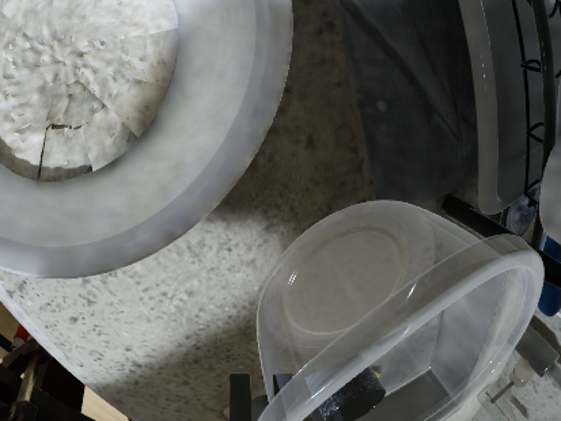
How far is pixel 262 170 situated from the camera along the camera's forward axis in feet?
0.527

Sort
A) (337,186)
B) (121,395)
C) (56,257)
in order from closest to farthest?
(56,257) < (337,186) < (121,395)

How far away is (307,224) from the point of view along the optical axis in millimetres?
183

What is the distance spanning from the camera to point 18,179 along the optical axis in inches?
3.63

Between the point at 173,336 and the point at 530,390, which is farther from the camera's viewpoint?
the point at 530,390

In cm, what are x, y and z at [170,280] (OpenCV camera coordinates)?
(-6.5, 4.2, 17.0)

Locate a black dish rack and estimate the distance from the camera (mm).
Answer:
(557, 272), 123 mm

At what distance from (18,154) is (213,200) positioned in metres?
0.090

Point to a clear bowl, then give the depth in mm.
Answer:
(370, 302), 82 mm

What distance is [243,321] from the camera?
7.89 inches

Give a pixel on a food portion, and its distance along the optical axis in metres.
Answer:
(4,35), 0.074 metres

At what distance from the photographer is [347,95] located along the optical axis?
0.158 meters

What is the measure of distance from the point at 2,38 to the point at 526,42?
0.295 m

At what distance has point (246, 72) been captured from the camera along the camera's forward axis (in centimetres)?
8.4

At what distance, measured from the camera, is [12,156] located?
0.090 meters

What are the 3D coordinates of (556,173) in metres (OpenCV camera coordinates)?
(0.126, -0.018, 0.100)

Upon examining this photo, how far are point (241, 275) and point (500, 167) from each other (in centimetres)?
19.1

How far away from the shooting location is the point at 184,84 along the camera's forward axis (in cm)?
11.5

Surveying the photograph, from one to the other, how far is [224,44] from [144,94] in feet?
0.149

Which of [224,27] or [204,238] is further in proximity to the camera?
[204,238]
